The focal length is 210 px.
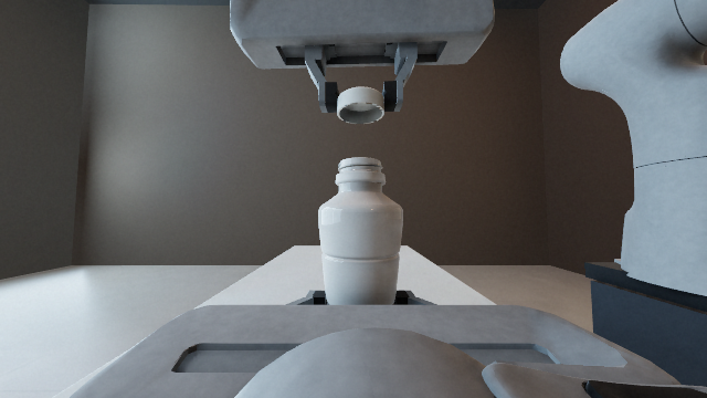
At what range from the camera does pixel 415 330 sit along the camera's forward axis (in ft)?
0.313

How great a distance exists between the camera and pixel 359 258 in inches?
5.29

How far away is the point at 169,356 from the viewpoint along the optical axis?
0.256ft

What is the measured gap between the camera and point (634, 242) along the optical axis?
26.6cm

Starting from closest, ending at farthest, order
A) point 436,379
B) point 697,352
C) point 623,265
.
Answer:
1. point 436,379
2. point 697,352
3. point 623,265

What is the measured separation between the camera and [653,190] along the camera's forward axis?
24.8cm

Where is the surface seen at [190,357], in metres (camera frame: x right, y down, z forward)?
(-0.064, 0.062, 0.081)

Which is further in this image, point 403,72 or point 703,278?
point 703,278

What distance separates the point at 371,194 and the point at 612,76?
0.403 metres

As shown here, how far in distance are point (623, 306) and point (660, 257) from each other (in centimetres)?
7.5

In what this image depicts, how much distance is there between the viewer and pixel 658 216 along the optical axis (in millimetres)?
241

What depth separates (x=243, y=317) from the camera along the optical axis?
0.106m

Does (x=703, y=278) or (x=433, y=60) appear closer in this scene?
(x=433, y=60)

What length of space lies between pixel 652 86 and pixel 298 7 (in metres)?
0.408

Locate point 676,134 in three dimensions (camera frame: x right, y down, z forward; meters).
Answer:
(0.358, -0.072, 0.230)

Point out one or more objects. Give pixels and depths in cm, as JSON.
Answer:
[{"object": "white bottle cap", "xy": [348, 111], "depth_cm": 18.4}]

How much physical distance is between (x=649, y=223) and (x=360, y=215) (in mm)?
372

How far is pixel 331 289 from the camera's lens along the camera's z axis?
5.65 inches
